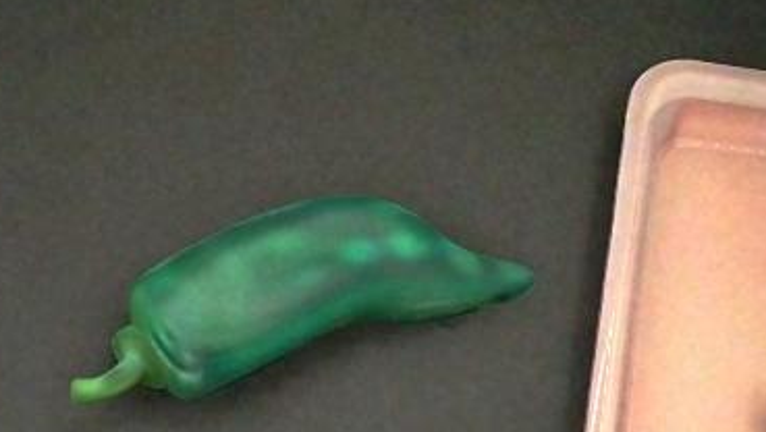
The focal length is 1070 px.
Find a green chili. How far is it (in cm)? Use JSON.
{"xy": [289, 264], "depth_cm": 22.6}
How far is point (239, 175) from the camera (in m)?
0.261
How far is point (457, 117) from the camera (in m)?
0.275
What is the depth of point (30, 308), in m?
0.241
